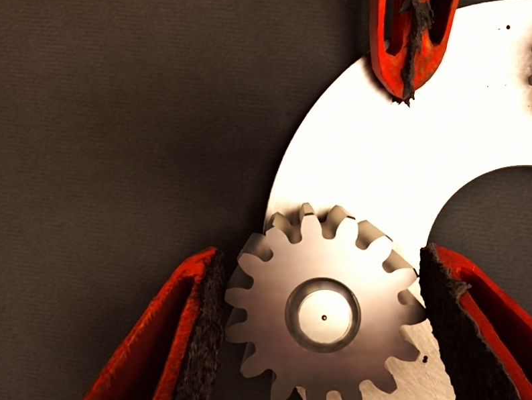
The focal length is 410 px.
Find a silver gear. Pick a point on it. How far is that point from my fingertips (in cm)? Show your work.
Where the fingertips would meet: at (318, 272), depth: about 9.8 cm
Silver gear: at (391, 276), depth: about 8.4 cm
Ahead = object depth - fingertip depth = 8.4 - 9.8 = -1.4 cm
Right of the fingertips: about 1.3 cm
Down from the fingertips: about -0.3 cm
Distance = sqrt(ahead^2 + right^2 + down^2) = sqrt((-1.4)^2 + 1.3^2 + (-0.3)^2) = 1.9 cm
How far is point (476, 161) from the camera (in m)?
0.11
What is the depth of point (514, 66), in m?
0.11
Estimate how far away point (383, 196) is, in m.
0.11
